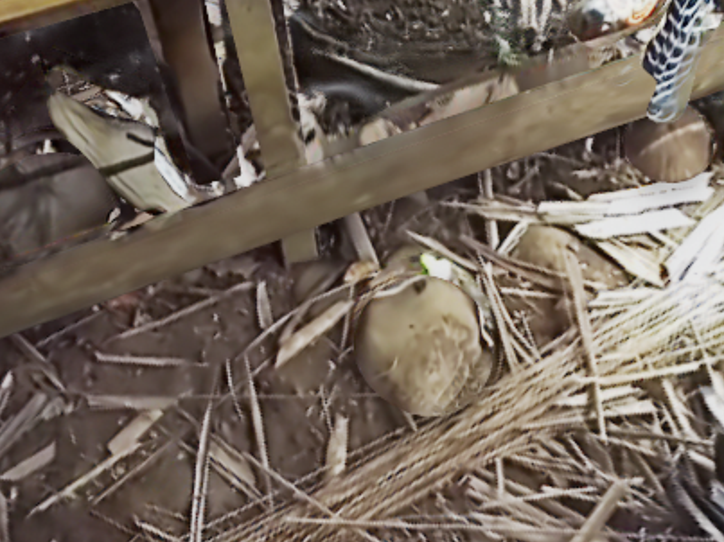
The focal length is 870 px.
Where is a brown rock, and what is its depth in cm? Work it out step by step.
Location: (408, 347)
Opposite edges: (373, 295), (475, 396)
Span in the image = √((475 − 373)² + (396 − 295)²) = 144 px
True span ≈ 17.5 cm
Depth = focal length × true span / span in the image = 870 × 17.5 / 144 = 105.7 cm
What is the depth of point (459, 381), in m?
0.968
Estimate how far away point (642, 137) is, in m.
1.149
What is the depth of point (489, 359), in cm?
100.7
